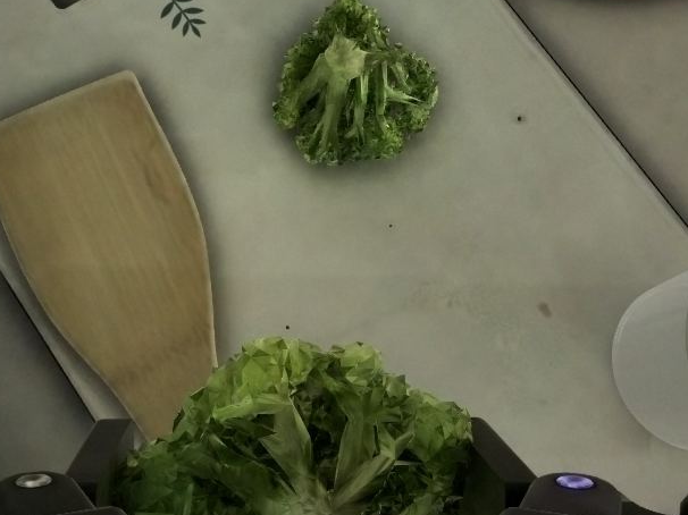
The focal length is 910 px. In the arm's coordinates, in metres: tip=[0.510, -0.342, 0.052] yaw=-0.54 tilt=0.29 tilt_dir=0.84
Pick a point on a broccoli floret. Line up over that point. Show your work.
Broccoli floret: at (327, 76)
Going straight down, the gripper lands at: (255, 452)
Error right in the picture: about 0.023 m
Error up in the picture: about 0.125 m
Picture right, in the arm's axes = (cos(yaw), sin(yaw)) = (cos(-0.54), sin(-0.54)) = (0.858, -0.514)
Picture up, in the arm's axes = (-sin(yaw), cos(yaw)) = (0.514, 0.858)
Move = error right * picture right + error up * picture up = 0.023 * (0.858, -0.514) + 0.125 * (0.514, 0.858) = (0.084, 0.095) m
Goal = tip + move = (0.510, -0.342) + (0.084, 0.095) = (0.594, -0.247) m
Distance to move = sqrt(0.084^2 + 0.095^2) = 0.127 m
Already lined up (within 0.02 m)? 0.127 >= 0.02, so no
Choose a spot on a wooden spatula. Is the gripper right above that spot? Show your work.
Wooden spatula: at (103, 273)
Going straight down, the gripper lands at: (255, 452)
Error right in the picture: about -0.052 m
Error up in the picture: about 0.059 m
Picture right, in the arm's axes = (cos(yaw), sin(yaw)) = (cos(-0.54), sin(-0.54)) = (0.858, -0.514)
Picture up, in the arm's axes = (-sin(yaw), cos(yaw)) = (0.514, 0.858)
Move = error right * picture right + error up * picture up = -0.052 * (0.858, -0.514) + 0.059 * (0.514, 0.858) = (-0.014, 0.077) m
Goal = tip + move = (0.510, -0.342) + (-0.014, 0.077) = (0.496, -0.265) m
Distance to move = sqrt((-0.014)^2 + 0.077^2) = 0.078 m
Lined up (within 0.02 m)? 0.078 >= 0.02, so no
